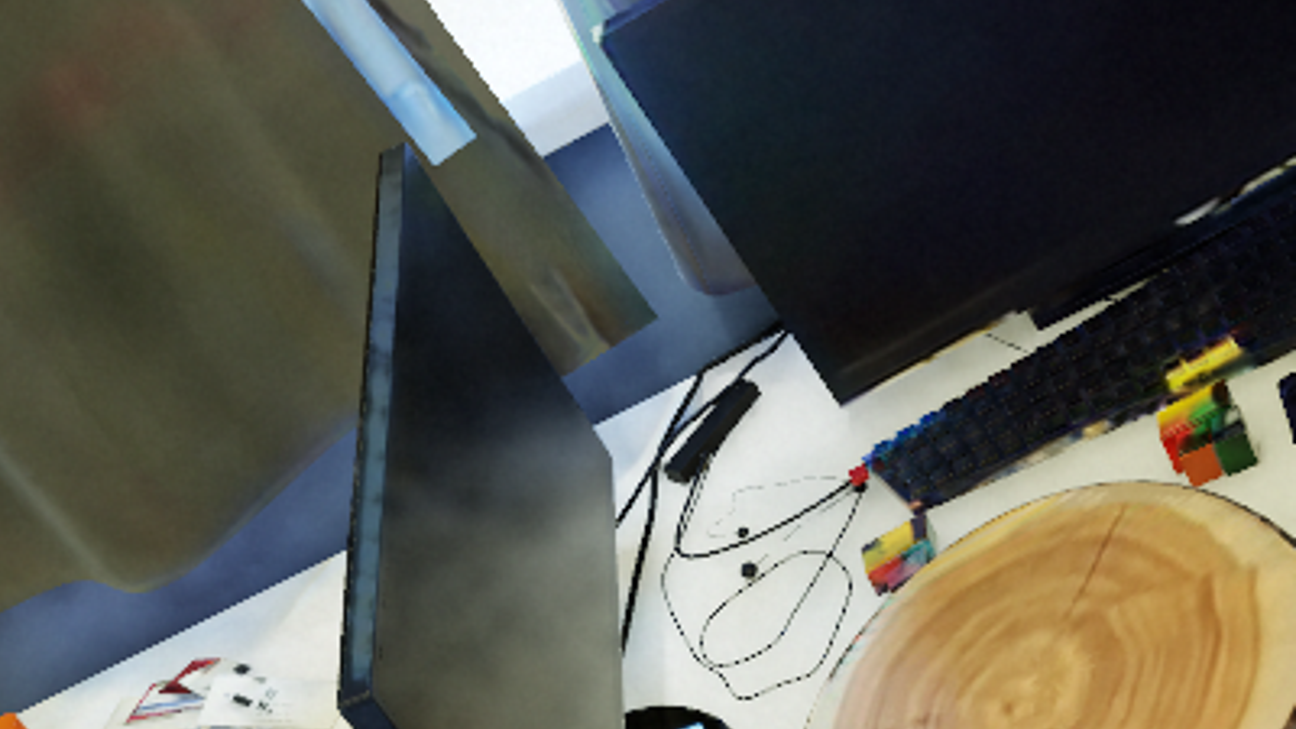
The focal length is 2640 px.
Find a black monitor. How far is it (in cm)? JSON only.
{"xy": [464, 529], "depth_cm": 163.3}
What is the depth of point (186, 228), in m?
2.026
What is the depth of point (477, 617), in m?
1.594
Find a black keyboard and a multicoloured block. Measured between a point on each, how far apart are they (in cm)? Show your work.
Black keyboard: pixel (1210, 335), depth ≈ 191.6 cm
Multicoloured block: pixel (889, 542), depth ≈ 190.7 cm
Gap in the image plane ≈ 27.8 cm
Depth gap = 191.6 − 190.7 = 0.9 cm
Straight-line distance = √(gap in the image plane² + depth gap²) = √(27.8² + 0.9²) = 27.8 cm
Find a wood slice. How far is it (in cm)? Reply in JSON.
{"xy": [1077, 649], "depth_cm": 167.8}
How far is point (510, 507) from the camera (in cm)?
173.2
